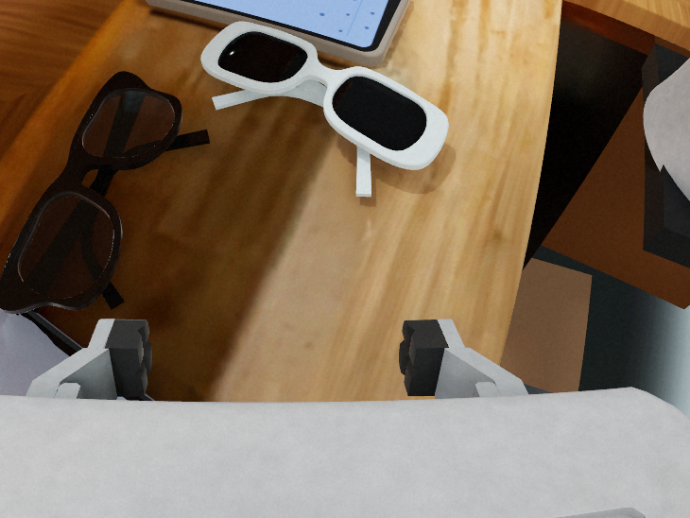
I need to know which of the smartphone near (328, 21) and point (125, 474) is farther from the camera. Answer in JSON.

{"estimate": "smartphone near (328, 21)"}

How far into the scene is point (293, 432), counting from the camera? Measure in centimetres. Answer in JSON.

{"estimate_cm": 12.2}

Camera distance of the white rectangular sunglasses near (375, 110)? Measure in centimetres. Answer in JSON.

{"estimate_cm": 33.7}

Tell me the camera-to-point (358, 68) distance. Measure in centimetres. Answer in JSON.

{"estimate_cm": 34.7}

